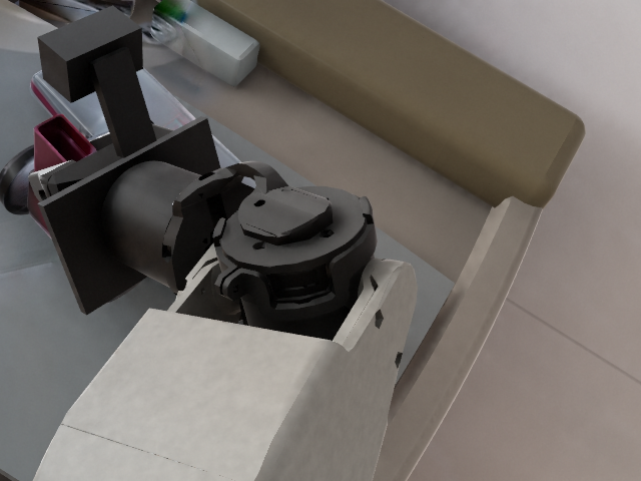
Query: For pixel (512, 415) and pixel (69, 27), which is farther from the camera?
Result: pixel (512, 415)
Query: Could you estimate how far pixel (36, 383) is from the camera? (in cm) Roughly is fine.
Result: 57 cm
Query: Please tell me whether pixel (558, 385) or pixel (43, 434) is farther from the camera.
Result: pixel (558, 385)
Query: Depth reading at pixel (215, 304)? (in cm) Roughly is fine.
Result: 38 cm
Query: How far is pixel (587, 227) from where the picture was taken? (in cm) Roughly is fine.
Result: 95 cm
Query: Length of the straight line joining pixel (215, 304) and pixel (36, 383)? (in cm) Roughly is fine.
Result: 25 cm
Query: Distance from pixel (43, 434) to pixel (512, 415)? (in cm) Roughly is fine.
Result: 83 cm
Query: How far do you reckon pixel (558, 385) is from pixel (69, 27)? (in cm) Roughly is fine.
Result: 91 cm
